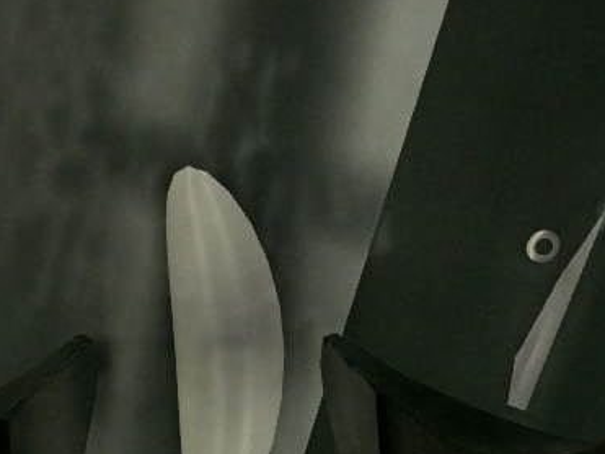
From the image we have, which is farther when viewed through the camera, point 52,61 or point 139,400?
point 139,400

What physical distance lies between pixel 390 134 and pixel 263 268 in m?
0.051

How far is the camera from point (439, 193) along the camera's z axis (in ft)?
0.530

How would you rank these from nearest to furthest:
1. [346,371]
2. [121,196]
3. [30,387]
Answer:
[30,387], [346,371], [121,196]

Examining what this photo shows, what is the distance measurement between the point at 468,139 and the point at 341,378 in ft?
0.250

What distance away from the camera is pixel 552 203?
167 millimetres

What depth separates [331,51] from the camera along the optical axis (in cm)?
15.0

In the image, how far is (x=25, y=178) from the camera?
144mm

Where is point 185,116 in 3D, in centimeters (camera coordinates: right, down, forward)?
(-3.2, -3.0, 14.7)

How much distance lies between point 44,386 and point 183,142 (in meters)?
0.075

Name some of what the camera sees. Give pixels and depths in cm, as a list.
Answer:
- white crescent (235,314): 14.9 cm

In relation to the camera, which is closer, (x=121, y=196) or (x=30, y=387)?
(x=30, y=387)

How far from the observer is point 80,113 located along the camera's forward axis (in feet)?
0.469

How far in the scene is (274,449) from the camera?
17.0 cm

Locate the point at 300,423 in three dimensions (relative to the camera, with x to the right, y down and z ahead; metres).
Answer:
(-0.001, 0.062, 0.170)

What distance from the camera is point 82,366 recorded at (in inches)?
5.00

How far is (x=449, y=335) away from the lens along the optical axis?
0.171 metres

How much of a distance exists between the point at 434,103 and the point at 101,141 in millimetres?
92
